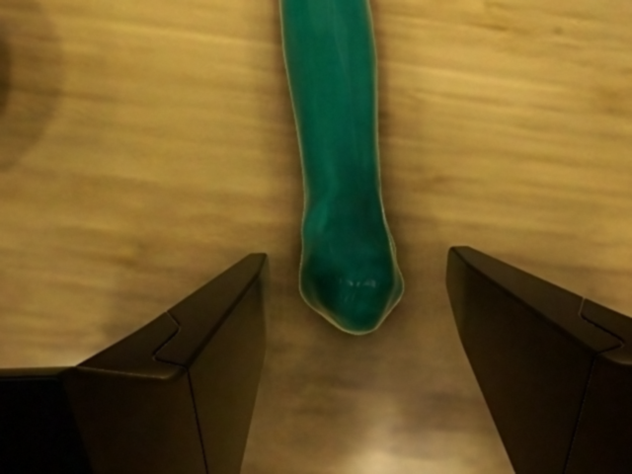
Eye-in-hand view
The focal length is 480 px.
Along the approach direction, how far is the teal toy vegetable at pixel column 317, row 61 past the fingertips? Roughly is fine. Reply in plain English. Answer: The teal toy vegetable is 1 inch ahead.
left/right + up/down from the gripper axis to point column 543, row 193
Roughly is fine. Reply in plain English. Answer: Needs 2 inches to the right and 0 inches up to point at point column 543, row 193.
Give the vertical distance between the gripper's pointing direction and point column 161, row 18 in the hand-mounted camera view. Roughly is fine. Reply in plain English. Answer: Estimate: 2 inches up.
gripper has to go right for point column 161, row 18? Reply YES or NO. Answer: NO.
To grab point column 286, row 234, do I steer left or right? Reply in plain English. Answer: Easy: left.
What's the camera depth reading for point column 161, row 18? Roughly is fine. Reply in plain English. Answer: Depth: 6 inches.
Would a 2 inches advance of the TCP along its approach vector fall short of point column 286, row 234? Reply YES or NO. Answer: NO.
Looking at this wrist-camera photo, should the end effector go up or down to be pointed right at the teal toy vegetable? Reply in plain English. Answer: Go up to aim at the teal toy vegetable.
